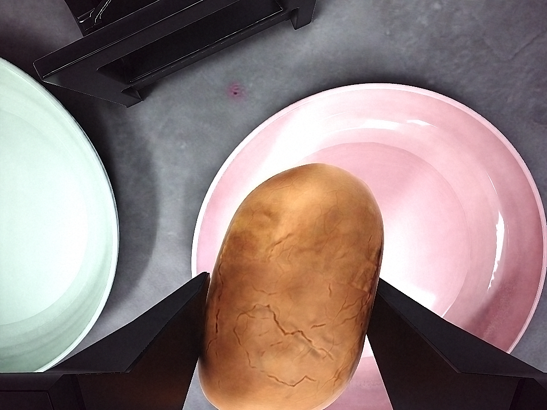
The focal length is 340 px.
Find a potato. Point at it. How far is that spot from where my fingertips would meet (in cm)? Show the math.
Where the fingertips would meet: at (284, 284), depth: about 12.4 cm
Potato: at (298, 217), depth: about 9.1 cm
Forward = object depth - fingertip depth = 9.1 - 12.4 = -3.3 cm
Right of the fingertips: about 0.3 cm
Down from the fingertips: about -2.6 cm
Straight-line distance = sqrt(forward^2 + right^2 + down^2) = sqrt((-3.3)^2 + 0.3^2 + (-2.6)^2) = 4.2 cm
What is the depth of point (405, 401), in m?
0.088
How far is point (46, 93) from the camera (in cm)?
17.1
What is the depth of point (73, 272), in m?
0.212
